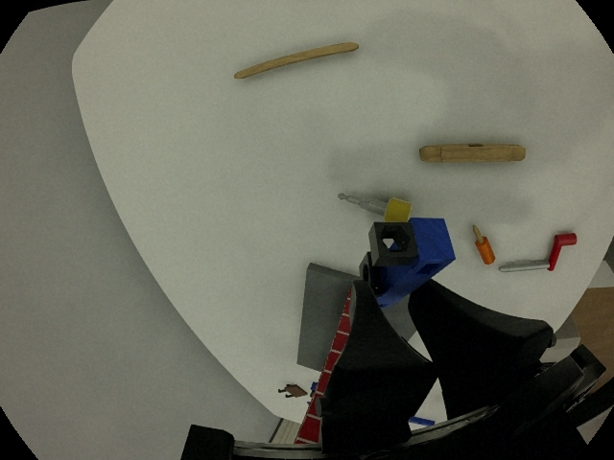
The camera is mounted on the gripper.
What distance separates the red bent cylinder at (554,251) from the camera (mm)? About 115mm from the camera.
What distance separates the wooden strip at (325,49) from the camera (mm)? About 109mm from the camera.
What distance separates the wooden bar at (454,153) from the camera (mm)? About 116mm from the camera.
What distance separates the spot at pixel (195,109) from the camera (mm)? About 165mm from the camera.
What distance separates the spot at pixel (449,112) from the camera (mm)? About 112mm from the camera.
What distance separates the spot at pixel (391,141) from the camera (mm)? About 134mm from the camera.
